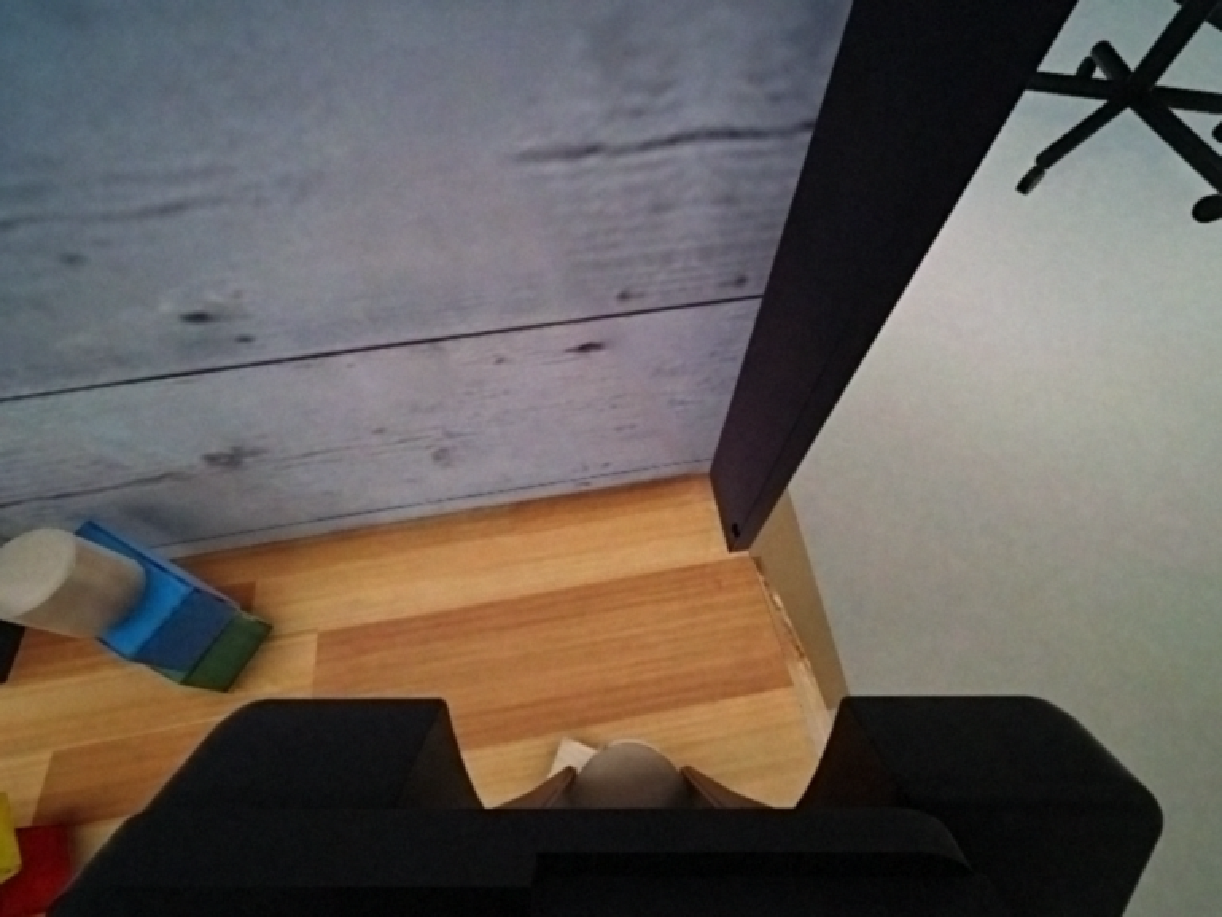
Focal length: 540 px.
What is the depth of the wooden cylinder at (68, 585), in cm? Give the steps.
True size ≈ 3.3 cm
Opposite edges: (57, 633), (80, 536)
Size in pixels = √((80 - 57)² + (633 - 536)²) = 100 px
Depth = focal length · true size / size in pixels = 540 · 3.3 / 100 = 17.8 cm
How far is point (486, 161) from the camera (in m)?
0.123
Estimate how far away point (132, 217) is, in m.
0.120
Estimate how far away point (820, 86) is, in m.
0.121
